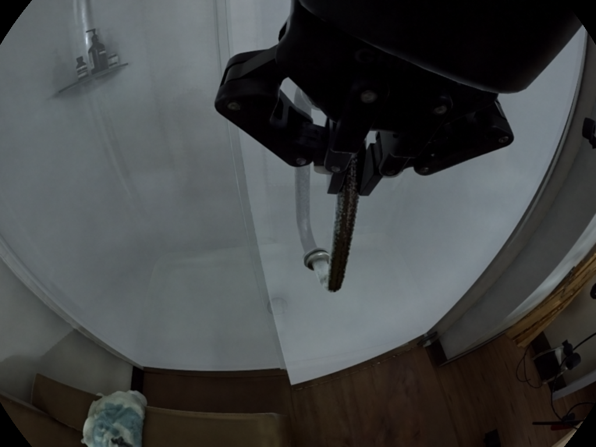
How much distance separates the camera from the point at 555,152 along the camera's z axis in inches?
13.78

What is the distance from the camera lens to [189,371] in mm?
936

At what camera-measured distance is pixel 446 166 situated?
0.11 metres

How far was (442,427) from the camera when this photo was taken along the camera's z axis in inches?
27.42

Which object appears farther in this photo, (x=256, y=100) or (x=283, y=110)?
(x=283, y=110)

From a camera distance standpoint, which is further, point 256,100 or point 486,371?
point 486,371

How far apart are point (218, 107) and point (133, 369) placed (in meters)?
1.33

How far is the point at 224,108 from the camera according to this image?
7.7cm

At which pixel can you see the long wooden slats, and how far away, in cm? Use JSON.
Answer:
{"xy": [545, 312], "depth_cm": 74.1}

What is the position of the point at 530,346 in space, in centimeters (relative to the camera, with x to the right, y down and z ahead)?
(151.8, 80.4, 87.8)

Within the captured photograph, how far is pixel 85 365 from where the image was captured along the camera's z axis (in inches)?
21.07

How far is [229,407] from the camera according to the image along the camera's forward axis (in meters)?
0.84

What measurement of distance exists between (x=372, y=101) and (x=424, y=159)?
60 millimetres

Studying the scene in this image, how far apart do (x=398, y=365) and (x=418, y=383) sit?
149 millimetres

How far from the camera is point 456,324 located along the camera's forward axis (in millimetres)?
839

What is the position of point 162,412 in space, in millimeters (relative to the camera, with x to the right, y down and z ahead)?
(-265, 371, 311)

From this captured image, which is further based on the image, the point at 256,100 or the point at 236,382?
the point at 236,382

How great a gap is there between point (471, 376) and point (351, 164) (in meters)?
1.44
